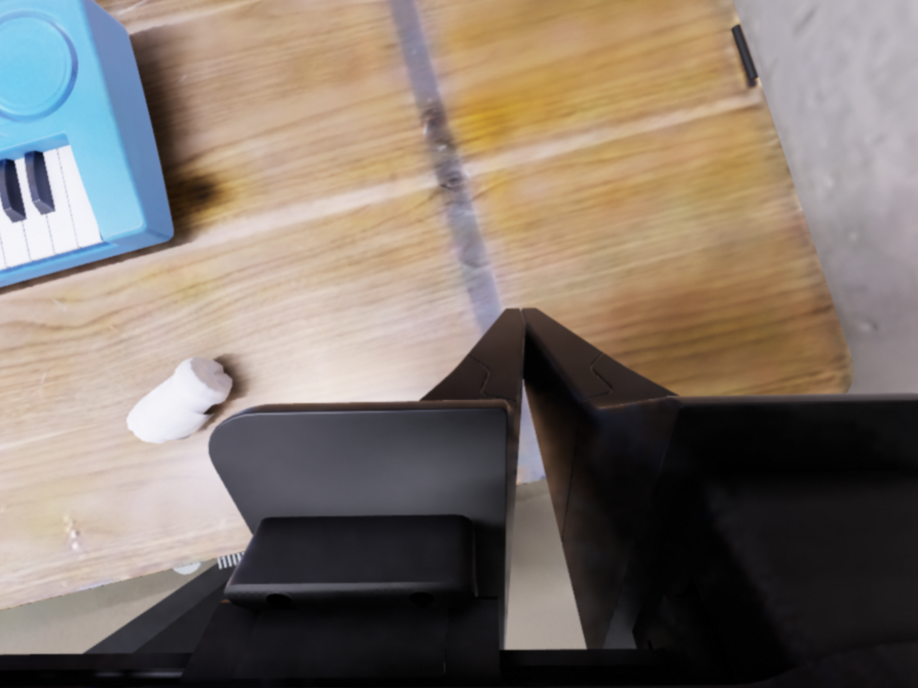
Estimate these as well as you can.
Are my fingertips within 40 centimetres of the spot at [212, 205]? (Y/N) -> Y.
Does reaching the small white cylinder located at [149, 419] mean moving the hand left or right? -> left
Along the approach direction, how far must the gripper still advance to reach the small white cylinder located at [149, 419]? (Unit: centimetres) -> 8.6
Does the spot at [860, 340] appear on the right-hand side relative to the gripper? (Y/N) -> Y.
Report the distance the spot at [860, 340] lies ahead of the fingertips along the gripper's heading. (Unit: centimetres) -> 11.7
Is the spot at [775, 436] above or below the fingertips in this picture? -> Below.
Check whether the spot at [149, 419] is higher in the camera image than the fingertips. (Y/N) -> N.
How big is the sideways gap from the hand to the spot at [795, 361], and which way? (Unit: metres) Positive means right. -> +0.196
